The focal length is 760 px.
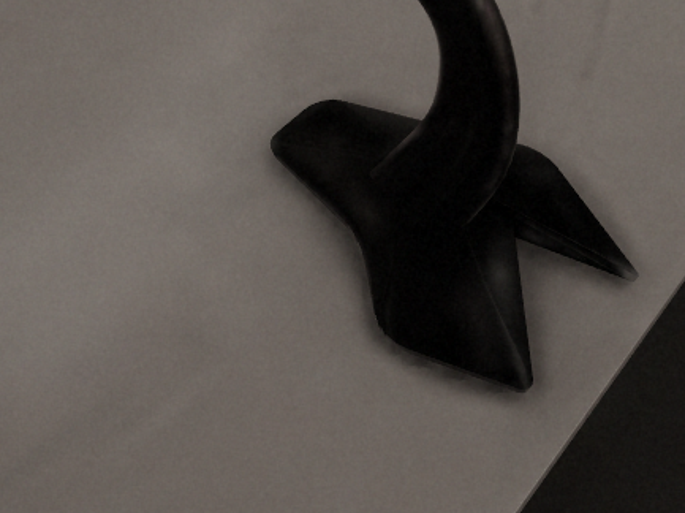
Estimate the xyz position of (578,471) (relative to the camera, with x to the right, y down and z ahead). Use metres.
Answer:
(0.314, 0.285, 0.971)

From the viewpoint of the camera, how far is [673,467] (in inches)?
37.58

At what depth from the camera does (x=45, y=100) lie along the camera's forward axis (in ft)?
1.35

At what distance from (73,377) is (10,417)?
0.085ft

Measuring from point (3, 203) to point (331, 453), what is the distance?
195mm

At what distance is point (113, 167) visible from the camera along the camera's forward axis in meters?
0.39

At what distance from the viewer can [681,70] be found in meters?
0.38

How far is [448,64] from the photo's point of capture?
292 mm

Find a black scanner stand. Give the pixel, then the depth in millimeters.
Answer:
[424, 212], 304 millimeters

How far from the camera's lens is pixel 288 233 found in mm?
356

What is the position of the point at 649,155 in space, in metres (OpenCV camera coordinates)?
(0.152, -0.050, 0.355)

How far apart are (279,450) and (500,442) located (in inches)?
3.40

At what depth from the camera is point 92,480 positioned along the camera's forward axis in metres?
0.31

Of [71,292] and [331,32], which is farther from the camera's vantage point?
[331,32]

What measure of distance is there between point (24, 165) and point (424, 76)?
0.20 m

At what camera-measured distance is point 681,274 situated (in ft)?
1.05
